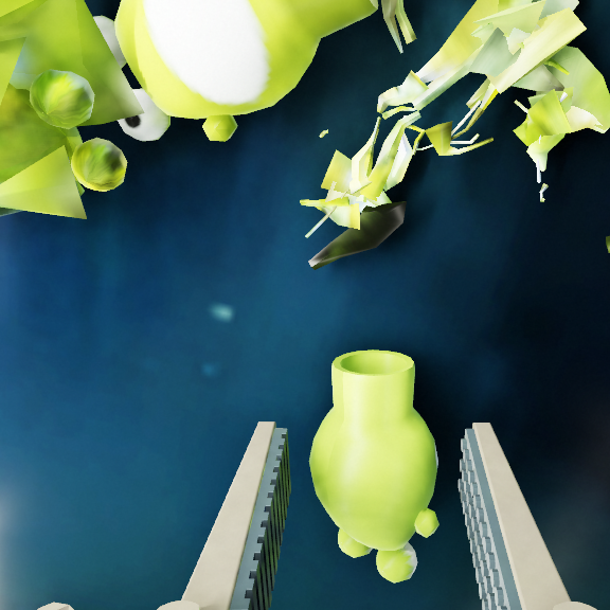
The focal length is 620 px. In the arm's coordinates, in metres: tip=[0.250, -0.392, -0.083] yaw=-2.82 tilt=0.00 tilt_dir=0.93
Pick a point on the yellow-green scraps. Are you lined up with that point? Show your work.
Yellow-green scraps: at (500, 34)
Spot straight below the gripper: (374, 420)
Error right in the picture ≈ 0.025 m
Error up in the picture ≈ 0.097 m
Picture right, in the arm's axes = (cos(yaw), sin(yaw)) = (cos(-2.82), sin(-2.82)) = (-0.949, -0.316)
Picture up, in the arm's axes = (-sin(yaw), cos(yaw)) = (0.316, -0.949)
Move = error right · picture right + error up · picture up = 0.025 · (-0.949, -0.316) + 0.097 · (0.316, -0.949) = (0.007, -0.100) m
New position = tip + move = (0.250, -0.392) + (0.007, -0.100) = (0.257, -0.492) m
Distance to move = √(0.007² + (-0.100)²) = 0.100 m
Lined up (within 0.02 m)? 0.100 ≥ 0.02, so no
